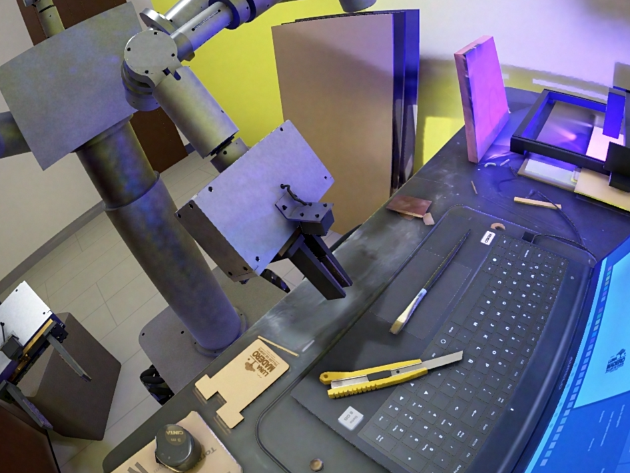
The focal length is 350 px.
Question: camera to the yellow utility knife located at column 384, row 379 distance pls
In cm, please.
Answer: 34.1cm

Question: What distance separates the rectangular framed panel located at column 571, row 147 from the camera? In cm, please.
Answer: 63.3cm

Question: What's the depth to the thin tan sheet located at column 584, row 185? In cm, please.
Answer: 51.6cm

